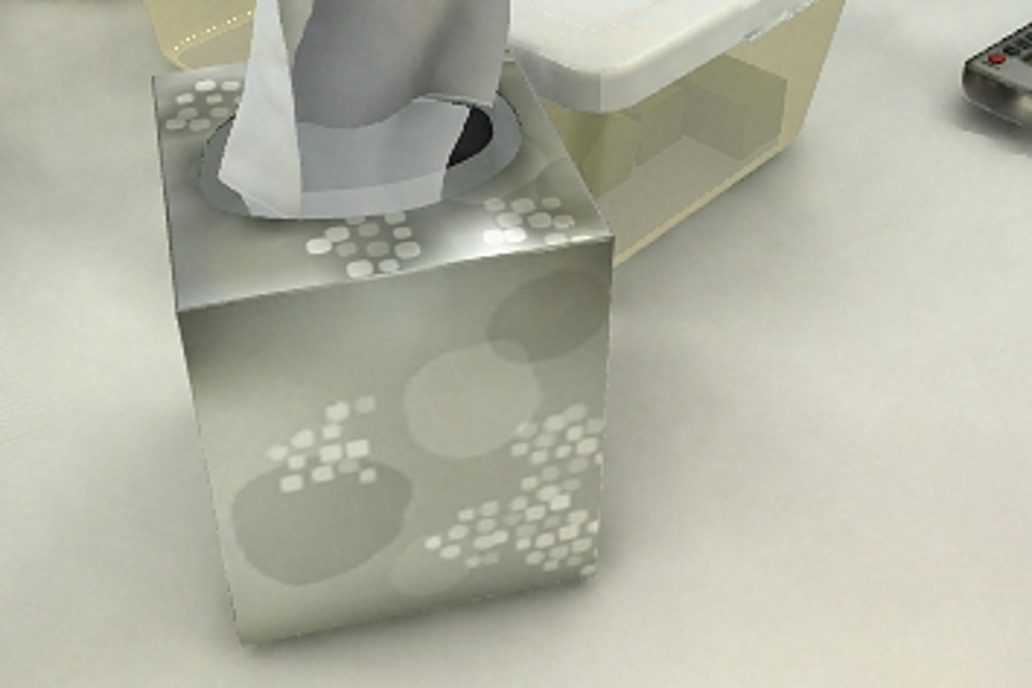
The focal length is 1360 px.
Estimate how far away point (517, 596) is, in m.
0.408
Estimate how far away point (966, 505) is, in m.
0.425
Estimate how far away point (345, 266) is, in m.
0.332
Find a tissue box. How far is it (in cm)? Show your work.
Position in the image: (403, 208)
Edges: (163, 181), (544, 111)
Span in pixels = √((544 − 163)² + (181 − 111)²) = 387 px
True span ≈ 10.7 cm
Depth = focal length × true span ÷ span in pixels = 1360 × 10.7 ÷ 387 = 37.6 cm
